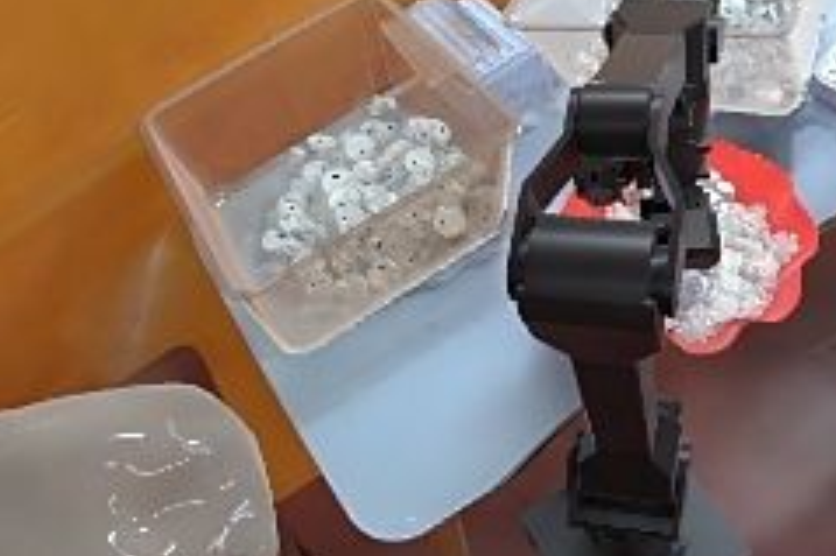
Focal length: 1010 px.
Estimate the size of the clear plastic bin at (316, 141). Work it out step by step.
Physical size ≈ 30.2 cm
Edge pixels: (200, 248), (479, 80)
Size in pixels = √((479 − 200)² + (248 − 80)²) = 326 px
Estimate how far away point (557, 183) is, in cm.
52.4
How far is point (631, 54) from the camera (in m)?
0.57
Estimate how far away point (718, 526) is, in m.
0.78
